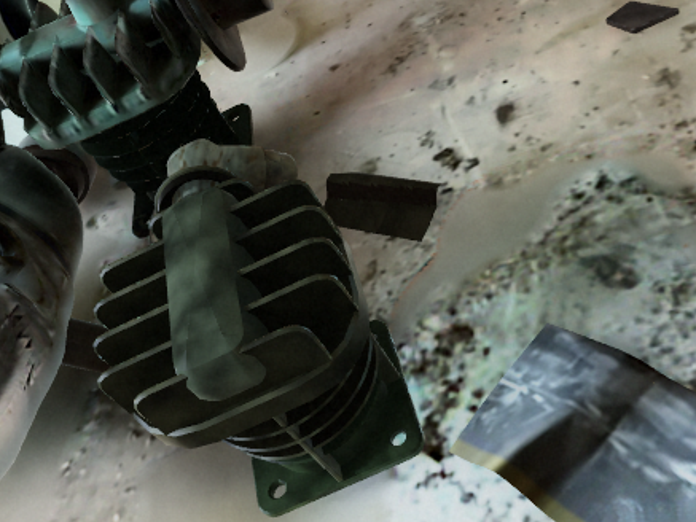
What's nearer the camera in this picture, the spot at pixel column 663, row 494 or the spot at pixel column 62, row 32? The spot at pixel column 663, row 494.
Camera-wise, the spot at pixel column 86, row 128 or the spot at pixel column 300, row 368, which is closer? The spot at pixel column 300, row 368.
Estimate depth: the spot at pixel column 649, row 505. 282 mm.
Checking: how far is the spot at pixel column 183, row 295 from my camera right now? 274 mm.
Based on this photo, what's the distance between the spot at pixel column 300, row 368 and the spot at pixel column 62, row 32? 264 mm.
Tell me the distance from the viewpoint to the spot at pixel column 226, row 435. 276 mm.
